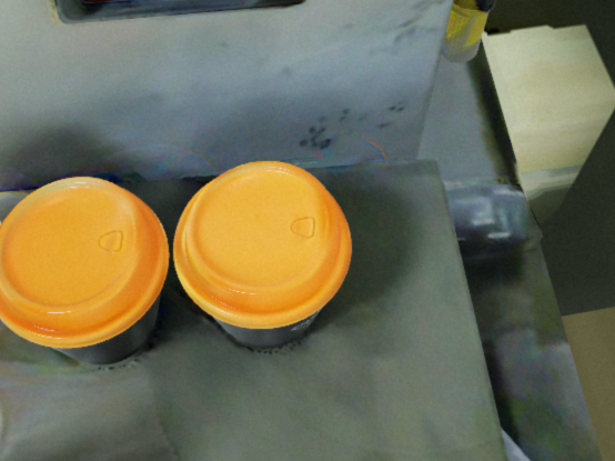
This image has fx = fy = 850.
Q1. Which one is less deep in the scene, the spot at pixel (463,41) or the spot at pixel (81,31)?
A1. The spot at pixel (81,31)

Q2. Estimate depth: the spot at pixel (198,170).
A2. 0.548 m

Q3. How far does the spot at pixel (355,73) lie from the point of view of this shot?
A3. 0.475 m

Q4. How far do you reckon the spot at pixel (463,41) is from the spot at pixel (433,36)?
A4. 0.095 m

